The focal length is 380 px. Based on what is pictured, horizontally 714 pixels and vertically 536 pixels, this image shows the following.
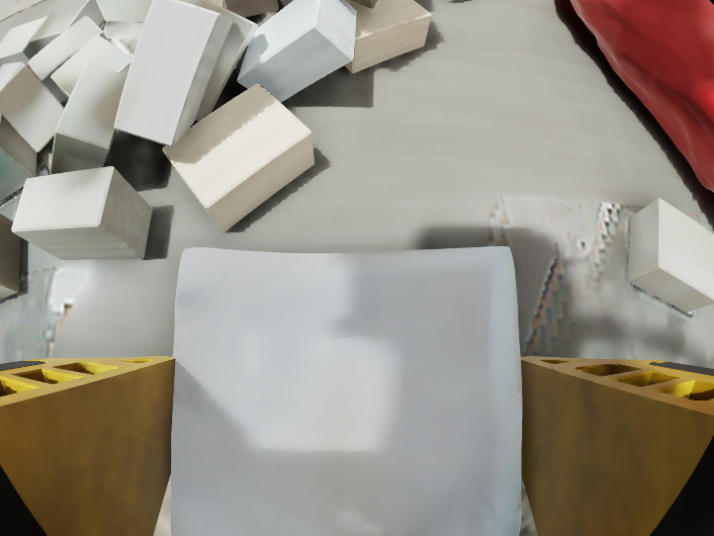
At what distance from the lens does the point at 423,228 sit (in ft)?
0.367

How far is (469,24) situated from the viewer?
0.144 m

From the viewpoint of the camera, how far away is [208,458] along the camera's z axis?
78mm

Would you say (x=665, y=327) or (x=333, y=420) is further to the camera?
(x=665, y=327)

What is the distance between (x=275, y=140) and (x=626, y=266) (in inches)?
4.83

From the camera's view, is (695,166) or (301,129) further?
(695,166)

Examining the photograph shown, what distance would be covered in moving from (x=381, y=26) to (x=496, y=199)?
72 millimetres

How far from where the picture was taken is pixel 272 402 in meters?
0.085

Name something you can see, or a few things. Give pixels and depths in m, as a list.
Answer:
- pale block [681,264]: 0.094 m

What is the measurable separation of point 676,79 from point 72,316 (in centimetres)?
23.1

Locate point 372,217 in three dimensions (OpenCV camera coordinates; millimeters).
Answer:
(5, -15, 112)

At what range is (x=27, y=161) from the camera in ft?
0.348

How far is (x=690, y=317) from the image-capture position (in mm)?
108

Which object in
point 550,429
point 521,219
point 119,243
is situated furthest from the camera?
point 521,219

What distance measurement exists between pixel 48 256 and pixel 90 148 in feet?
0.157

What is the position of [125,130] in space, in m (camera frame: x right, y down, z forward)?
(-0.058, -0.035, 0.080)

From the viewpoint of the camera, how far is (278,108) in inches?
4.00

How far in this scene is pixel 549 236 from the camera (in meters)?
0.114
